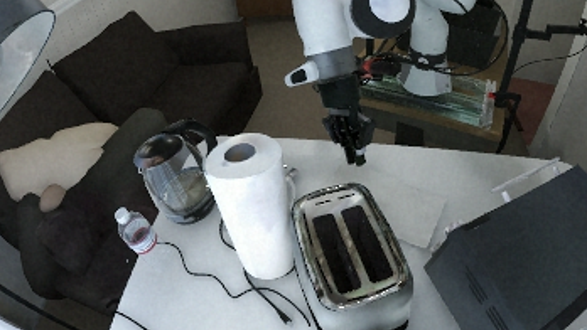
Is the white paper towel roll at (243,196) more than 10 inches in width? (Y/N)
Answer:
N.
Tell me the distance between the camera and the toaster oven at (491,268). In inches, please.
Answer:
About 16 inches.
